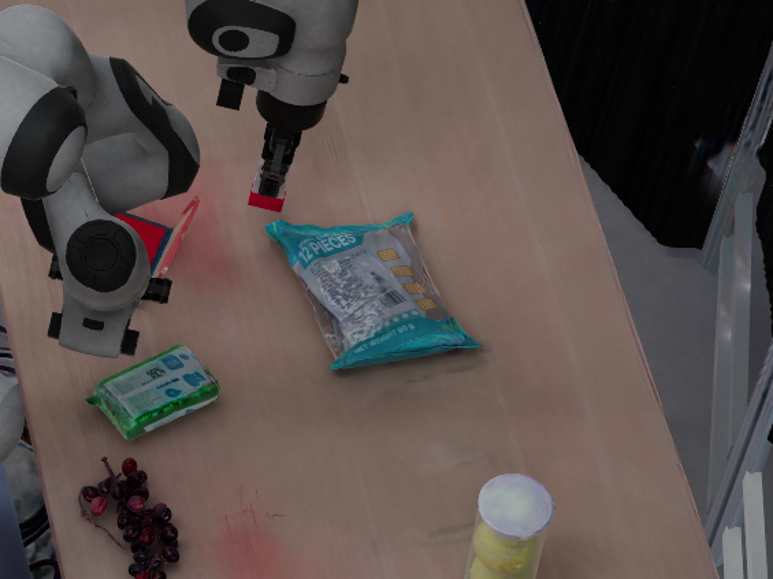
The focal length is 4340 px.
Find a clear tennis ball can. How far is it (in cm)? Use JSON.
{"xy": [494, 567], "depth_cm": 444.5}
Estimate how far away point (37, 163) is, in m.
3.875
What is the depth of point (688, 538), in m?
4.642
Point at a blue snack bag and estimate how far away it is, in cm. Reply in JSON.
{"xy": [400, 308], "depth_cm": 472.9}
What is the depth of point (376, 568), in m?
4.540
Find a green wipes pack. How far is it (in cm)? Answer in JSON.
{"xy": [149, 399], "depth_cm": 458.6}
